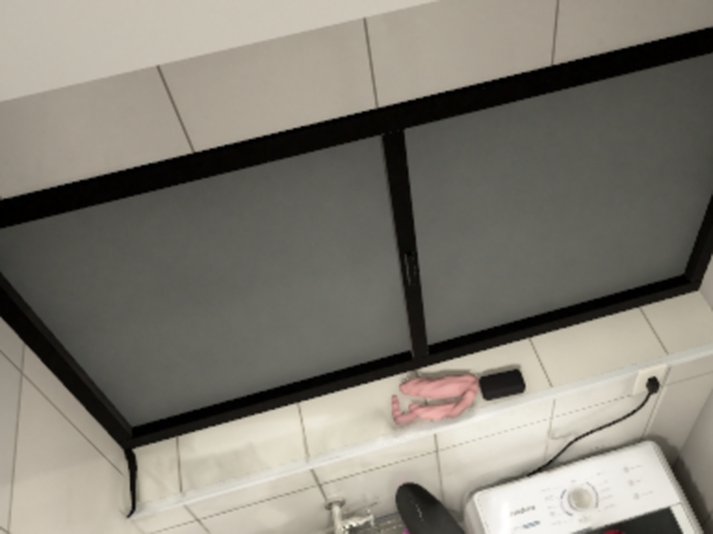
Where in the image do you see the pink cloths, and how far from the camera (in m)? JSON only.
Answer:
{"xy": [416, 390], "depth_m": 1.773}

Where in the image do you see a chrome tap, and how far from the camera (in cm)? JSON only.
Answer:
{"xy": [335, 508], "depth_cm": 190.5}

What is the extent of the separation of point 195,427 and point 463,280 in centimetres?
76.0

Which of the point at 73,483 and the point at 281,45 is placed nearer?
the point at 281,45

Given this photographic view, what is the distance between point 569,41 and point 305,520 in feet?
4.667

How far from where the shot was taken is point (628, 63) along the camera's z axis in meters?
1.230

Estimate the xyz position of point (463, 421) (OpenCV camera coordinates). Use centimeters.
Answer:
(26.1, 37.9, 173.6)

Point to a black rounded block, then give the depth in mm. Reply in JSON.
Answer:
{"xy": [515, 377], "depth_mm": 1747}

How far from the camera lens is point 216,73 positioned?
1.089m

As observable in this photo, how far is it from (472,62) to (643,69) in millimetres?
328

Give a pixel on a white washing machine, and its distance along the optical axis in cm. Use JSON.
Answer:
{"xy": [621, 490], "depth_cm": 193.1}

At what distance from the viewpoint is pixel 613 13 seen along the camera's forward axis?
45.63 inches

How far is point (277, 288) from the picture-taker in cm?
152.7

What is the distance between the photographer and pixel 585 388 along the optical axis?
5.750 feet

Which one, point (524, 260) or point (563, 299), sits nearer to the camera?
point (524, 260)

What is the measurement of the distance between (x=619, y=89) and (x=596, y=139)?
4.65 inches

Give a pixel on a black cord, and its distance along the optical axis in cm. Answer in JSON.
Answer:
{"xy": [652, 386], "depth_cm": 175.9}

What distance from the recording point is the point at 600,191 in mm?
1524

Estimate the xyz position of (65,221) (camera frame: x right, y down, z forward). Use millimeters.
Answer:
(-499, -78, 1268)

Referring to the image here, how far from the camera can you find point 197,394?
1758 mm

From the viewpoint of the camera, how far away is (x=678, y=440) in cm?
218.4

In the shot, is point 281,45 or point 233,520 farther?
point 233,520
